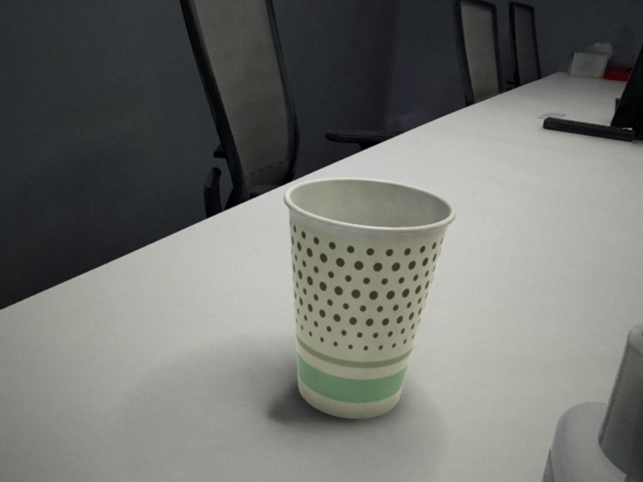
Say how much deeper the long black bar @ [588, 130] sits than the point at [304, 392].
0.94 m

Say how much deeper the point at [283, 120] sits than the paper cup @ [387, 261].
1.24 m

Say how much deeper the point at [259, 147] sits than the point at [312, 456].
1.10 m

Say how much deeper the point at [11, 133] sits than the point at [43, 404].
1.21 m

